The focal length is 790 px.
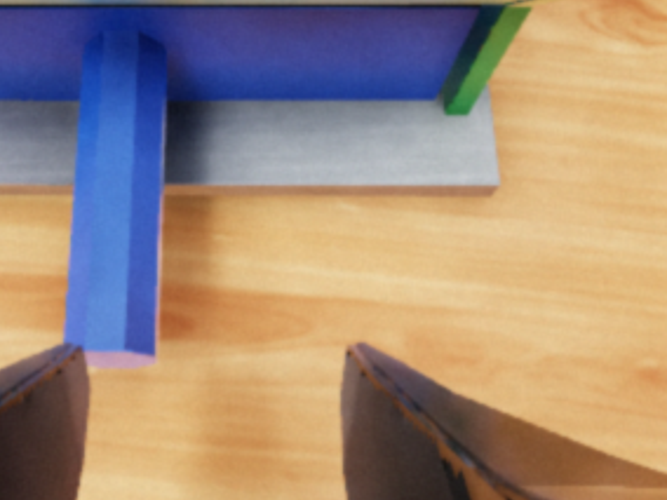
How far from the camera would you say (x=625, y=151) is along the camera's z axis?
0.217 m

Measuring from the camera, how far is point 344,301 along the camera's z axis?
0.194m

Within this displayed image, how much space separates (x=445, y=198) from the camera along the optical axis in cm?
20.6

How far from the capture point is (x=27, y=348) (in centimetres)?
17.9

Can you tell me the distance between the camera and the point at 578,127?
21.8 cm

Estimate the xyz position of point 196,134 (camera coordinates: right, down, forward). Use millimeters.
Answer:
(-35, -29, 193)

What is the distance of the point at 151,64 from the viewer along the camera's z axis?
0.167 m

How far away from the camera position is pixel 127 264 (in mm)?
149

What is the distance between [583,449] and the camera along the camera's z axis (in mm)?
66

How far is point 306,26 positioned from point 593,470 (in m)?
0.129

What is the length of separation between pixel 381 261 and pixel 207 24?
0.071 meters

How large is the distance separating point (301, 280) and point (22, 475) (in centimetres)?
11.8

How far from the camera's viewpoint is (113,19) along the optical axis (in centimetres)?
16.2

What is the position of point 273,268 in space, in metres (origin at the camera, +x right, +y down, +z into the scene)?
(-0.016, 0.005, 0.194)

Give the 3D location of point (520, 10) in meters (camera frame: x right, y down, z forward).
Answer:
(0.035, -0.047, 0.164)
